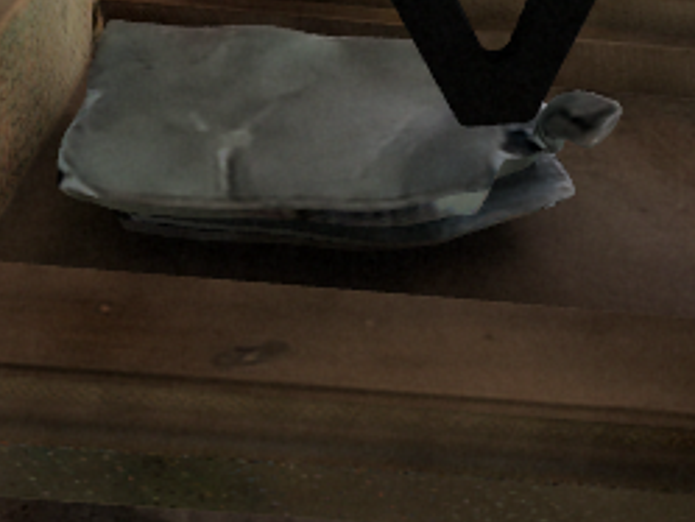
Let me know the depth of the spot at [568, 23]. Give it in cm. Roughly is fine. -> 17 cm from the camera.
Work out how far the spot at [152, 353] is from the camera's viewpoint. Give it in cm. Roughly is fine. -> Its depth is about 18 cm.
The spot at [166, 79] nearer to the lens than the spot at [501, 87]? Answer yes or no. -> no
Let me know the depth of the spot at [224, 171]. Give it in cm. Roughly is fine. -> The camera is 23 cm from the spot at [224, 171].
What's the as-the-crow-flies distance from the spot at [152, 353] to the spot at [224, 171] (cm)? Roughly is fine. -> approx 6 cm
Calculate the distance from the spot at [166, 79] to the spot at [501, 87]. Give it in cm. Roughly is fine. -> Around 10 cm, point to point.
